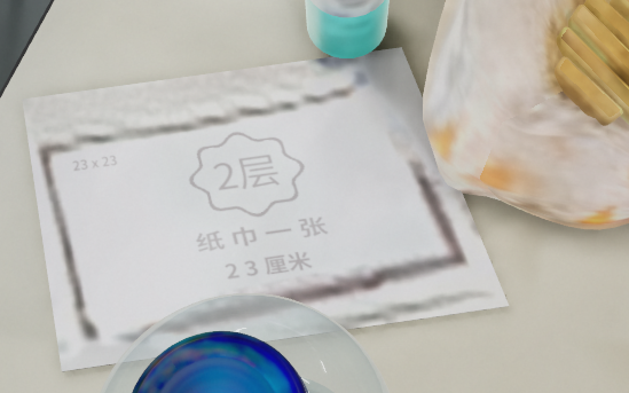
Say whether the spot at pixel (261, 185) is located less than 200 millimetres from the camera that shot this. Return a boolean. False
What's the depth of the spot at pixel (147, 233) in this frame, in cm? 36.7
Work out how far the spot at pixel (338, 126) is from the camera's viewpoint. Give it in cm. 38.2
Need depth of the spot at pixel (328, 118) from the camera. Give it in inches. 15.1
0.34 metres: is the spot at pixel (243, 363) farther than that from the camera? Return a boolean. False
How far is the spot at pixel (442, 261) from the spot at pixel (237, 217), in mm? 88
